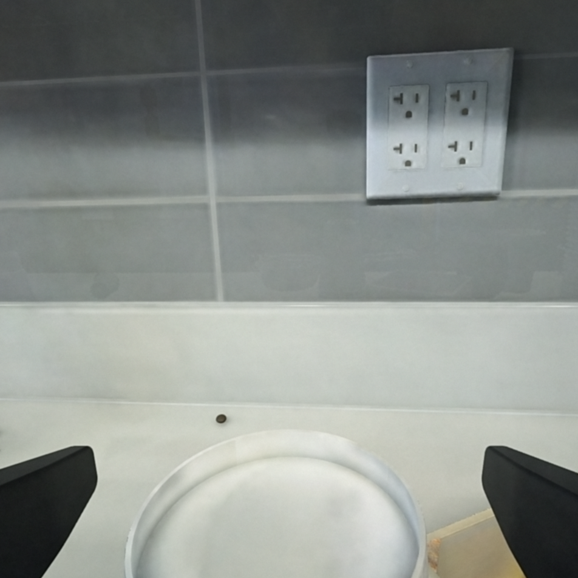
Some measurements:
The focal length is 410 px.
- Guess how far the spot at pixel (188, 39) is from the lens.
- about 35.9cm
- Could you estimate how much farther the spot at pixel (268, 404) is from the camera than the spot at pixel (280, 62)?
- about 6.9cm
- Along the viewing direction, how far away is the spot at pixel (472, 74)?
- about 32.6cm
